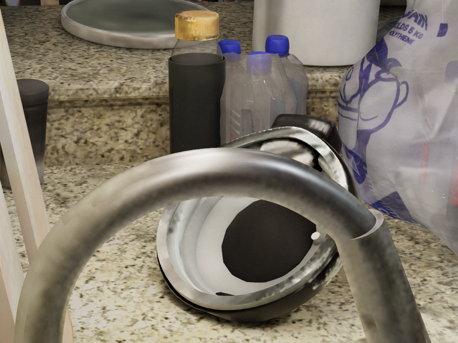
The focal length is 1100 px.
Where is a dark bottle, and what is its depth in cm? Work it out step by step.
Location: (191, 95)
Endpoints: (168, 96), (221, 96)
Span in pixels = 221 − 168 = 53 px
Actual span ≈ 6.5 cm
Depth = focal length × actual span ÷ span in pixels = 1100 × 6.5 ÷ 53 = 134.9 cm
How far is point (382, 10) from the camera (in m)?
1.89
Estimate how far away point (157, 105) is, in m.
1.48
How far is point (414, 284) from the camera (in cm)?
117.5
